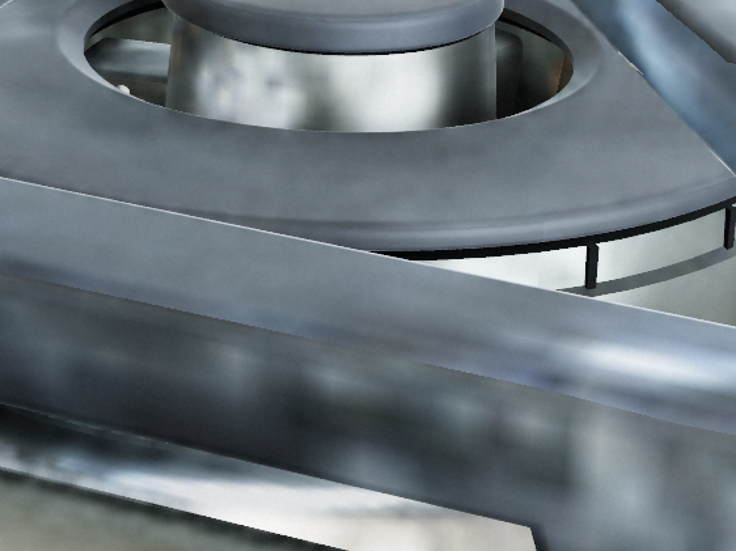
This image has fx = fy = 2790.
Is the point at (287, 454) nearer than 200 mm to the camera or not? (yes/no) Yes
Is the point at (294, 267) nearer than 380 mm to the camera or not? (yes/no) Yes
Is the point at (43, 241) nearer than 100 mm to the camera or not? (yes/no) No
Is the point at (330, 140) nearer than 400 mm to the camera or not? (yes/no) Yes
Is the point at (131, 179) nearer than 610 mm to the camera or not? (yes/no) Yes
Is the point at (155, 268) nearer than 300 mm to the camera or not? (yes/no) Yes
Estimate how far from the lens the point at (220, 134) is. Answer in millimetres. 291 mm
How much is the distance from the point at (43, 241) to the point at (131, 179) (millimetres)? 104 mm
